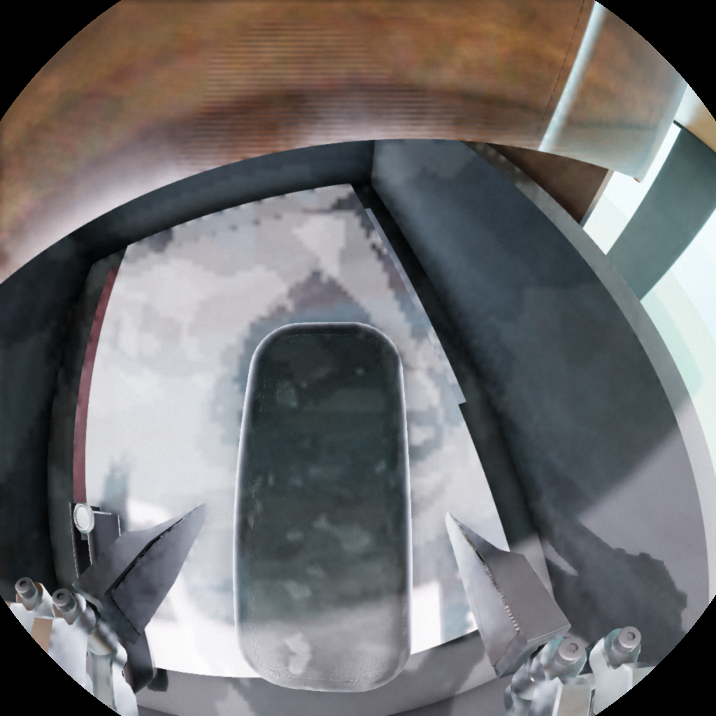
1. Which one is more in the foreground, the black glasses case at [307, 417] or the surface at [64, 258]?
black glasses case at [307, 417]
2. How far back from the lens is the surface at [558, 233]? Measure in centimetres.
8.1
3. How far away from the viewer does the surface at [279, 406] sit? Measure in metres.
0.102
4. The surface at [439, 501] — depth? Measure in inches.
4.6
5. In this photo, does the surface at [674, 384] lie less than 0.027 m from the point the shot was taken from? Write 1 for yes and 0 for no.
0
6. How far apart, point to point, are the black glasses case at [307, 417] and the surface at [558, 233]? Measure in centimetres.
11.0
